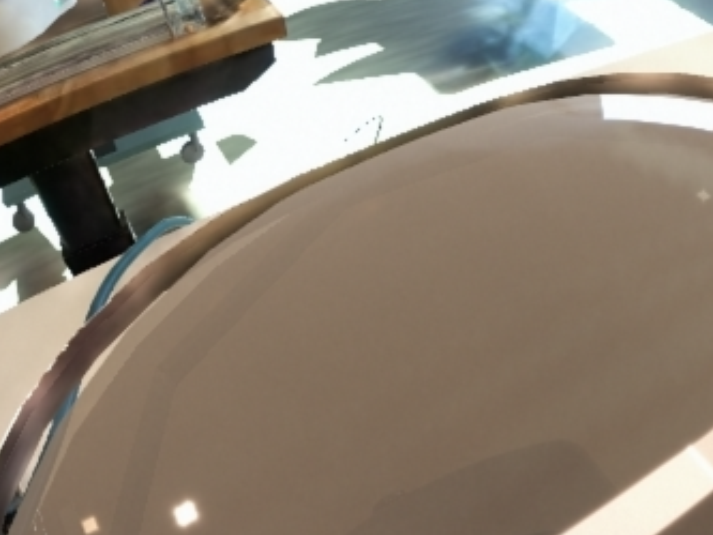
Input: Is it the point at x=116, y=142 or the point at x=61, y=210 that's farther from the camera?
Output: The point at x=116, y=142
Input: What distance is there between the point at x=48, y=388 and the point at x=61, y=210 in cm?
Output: 82.4 centimeters
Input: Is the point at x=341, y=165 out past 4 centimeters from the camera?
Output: Yes
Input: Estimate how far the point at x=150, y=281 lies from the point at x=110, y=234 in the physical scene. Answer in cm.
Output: 85.8 centimeters
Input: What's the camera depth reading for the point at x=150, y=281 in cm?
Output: 7.7 centimeters
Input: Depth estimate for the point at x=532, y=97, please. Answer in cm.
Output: 9.4 centimeters
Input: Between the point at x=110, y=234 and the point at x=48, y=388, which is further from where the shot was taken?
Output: The point at x=110, y=234
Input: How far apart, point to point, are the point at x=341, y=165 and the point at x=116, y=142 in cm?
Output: 189.7 centimeters
